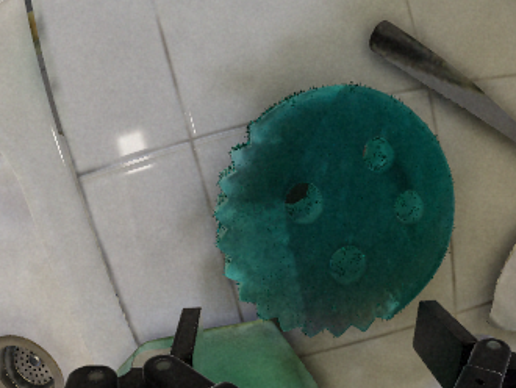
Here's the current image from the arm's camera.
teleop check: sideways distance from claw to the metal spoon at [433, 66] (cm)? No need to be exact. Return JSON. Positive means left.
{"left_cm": -6}
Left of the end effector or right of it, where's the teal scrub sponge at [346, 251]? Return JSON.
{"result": "right"}
